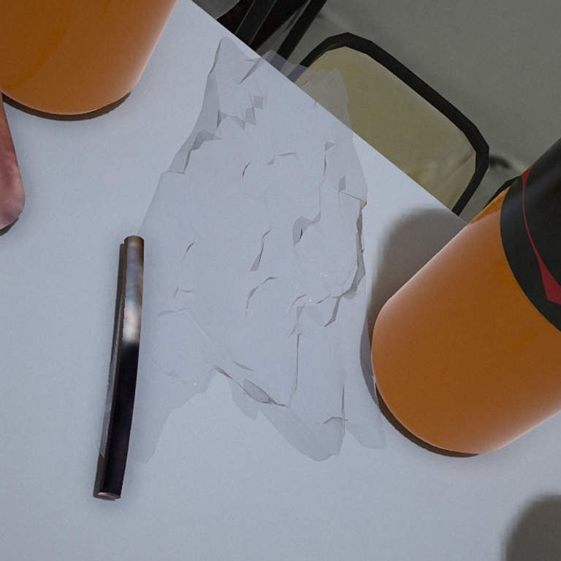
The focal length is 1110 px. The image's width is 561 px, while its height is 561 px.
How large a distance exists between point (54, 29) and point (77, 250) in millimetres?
62

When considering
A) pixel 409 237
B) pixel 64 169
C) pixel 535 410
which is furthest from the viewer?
pixel 409 237

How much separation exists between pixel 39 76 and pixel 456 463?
16.7cm

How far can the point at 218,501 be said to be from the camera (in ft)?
0.98

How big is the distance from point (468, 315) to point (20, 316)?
4.72 inches

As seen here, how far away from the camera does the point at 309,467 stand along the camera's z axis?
0.32 metres

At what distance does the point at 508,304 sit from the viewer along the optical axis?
27.7cm

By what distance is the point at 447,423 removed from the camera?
12.44 inches

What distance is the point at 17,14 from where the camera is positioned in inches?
11.81

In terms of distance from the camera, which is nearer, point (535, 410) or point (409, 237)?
point (535, 410)

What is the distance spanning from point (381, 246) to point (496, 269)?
9.0 centimetres

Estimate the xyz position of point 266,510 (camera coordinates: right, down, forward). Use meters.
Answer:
(-0.004, 0.063, 0.304)

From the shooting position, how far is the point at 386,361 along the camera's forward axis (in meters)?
0.32

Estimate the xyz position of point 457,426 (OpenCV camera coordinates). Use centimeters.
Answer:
(5.0, 4.1, 31.5)

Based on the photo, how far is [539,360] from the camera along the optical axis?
28.1 cm

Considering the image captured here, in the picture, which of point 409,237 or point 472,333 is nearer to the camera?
point 472,333

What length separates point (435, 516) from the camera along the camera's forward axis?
0.33 m

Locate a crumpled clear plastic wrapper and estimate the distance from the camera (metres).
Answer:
[250,309], 0.314 metres
